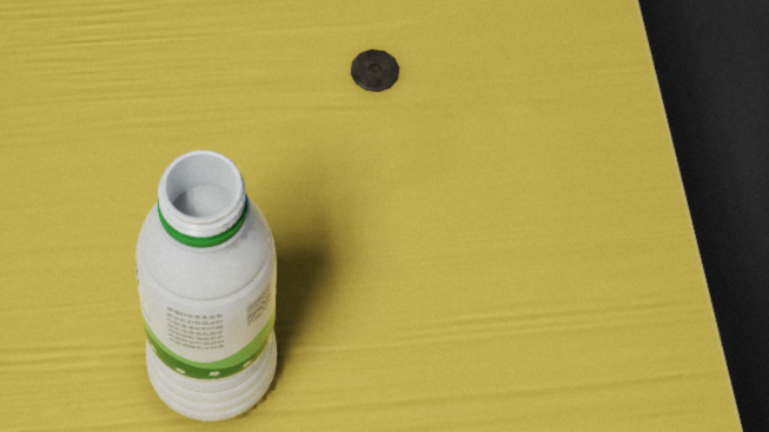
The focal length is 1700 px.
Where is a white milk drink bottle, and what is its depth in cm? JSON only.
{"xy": [210, 266], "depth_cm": 69.8}
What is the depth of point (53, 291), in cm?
85.8
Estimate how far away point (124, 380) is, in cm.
83.6
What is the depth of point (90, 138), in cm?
90.5
